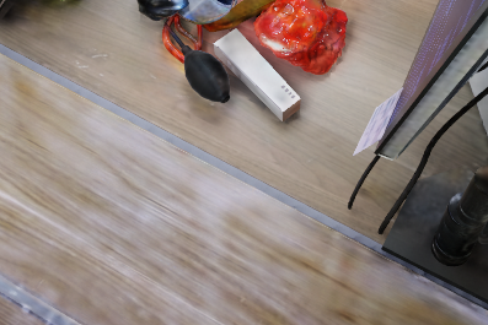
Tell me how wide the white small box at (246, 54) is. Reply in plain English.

That'd be about 0.04 metres.

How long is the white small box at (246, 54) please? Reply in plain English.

0.15 metres end to end.

